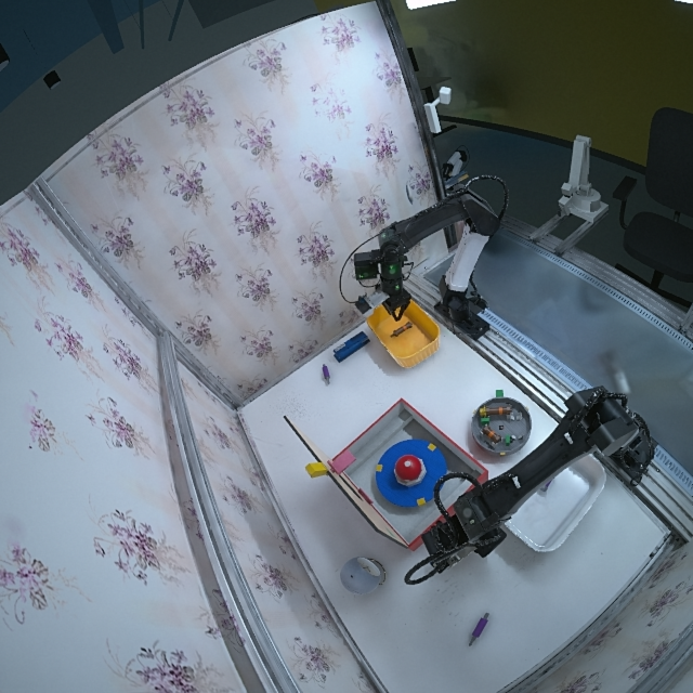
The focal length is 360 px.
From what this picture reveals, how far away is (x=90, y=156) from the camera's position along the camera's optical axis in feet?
2.030

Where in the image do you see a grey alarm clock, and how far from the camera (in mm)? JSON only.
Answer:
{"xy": [361, 567], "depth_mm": 660}

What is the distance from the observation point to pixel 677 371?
705mm

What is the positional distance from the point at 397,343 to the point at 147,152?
0.903m

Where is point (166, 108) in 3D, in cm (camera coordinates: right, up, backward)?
(-43.2, 56.9, -65.7)

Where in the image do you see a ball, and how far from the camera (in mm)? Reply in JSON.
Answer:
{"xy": [406, 468], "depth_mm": 777}

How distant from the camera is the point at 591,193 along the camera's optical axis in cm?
110.9

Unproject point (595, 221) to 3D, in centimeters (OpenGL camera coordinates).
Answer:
(97.3, 49.0, -112.1)

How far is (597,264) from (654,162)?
103.8 cm

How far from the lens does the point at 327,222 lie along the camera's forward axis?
1.066 m

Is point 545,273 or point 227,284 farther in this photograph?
point 545,273

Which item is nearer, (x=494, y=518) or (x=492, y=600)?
(x=494, y=518)

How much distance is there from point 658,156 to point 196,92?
2.105m

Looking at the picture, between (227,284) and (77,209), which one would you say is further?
(227,284)

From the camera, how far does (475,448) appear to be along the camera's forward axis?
83.3cm

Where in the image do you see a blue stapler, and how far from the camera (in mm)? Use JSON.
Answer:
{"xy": [364, 339], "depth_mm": 1159}

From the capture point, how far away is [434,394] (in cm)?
97.2

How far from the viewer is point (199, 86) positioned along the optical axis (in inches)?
26.15

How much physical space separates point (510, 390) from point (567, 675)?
2.402 feet

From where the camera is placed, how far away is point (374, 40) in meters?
0.771
